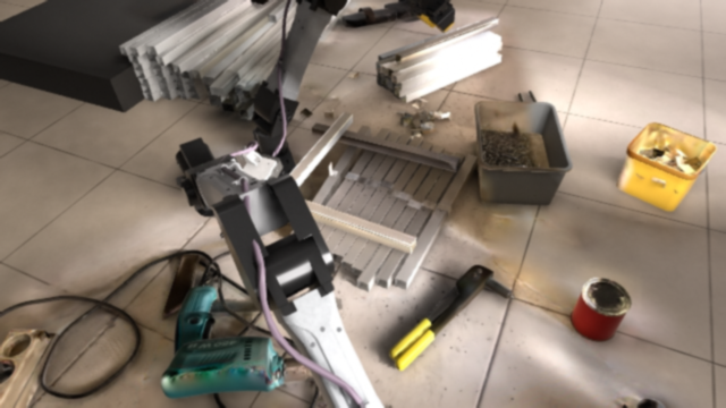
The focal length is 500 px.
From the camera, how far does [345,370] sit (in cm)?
51.8

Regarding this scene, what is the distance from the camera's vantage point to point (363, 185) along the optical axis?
3.413 ft

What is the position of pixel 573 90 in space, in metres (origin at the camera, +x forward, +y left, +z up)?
(1.317, -0.558, 0.302)

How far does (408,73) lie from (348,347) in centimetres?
87.4

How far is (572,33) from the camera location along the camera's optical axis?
5.100 feet

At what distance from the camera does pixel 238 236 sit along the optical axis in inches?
20.10

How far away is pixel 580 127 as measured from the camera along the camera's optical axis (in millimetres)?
1196

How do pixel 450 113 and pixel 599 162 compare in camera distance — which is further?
pixel 450 113

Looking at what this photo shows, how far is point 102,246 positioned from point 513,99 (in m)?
1.024

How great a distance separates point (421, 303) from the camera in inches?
33.45

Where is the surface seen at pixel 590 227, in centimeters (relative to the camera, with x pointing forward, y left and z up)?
(96.1, -44.0, -4.5)

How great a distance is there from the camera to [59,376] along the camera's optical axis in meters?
0.777

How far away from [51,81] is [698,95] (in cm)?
172.0

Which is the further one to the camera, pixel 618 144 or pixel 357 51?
pixel 357 51

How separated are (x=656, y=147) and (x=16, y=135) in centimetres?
151.9

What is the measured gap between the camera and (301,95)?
1351 millimetres

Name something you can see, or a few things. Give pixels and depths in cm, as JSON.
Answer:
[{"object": "black drill cord", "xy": [263, 331], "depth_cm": 80.8}, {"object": "metal profile", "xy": [447, 37], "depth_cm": 131.4}, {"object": "silver metal bar", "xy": [366, 279], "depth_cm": 86.2}, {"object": "stacked profile", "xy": [211, 26], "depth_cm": 138.6}]

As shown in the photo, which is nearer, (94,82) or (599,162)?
(599,162)
